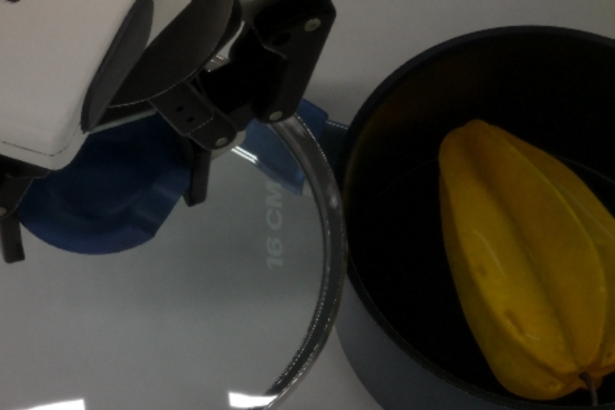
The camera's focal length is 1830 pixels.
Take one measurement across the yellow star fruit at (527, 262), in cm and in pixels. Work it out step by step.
Physical size: about 11.2 cm
Edge pixels: (527, 143), (527, 397)
Size in the image = 397 - 143 = 254 px
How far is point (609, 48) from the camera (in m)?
0.76
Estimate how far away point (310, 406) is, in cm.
77.3
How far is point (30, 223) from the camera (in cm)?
58.2
